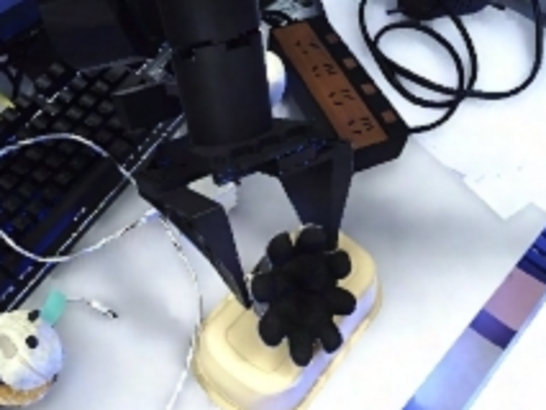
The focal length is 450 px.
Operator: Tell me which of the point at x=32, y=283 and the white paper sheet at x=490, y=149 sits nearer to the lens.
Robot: The point at x=32, y=283
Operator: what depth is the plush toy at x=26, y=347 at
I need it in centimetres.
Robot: 29.5 centimeters
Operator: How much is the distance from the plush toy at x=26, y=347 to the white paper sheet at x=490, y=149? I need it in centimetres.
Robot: 48.4 centimeters
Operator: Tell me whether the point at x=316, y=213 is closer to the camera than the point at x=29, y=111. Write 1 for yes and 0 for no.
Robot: 1
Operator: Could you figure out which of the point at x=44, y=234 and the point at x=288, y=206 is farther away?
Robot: The point at x=288, y=206
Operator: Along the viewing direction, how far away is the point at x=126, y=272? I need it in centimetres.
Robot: 40.1 centimeters
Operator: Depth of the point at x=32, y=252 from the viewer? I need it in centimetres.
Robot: 37.0 centimeters
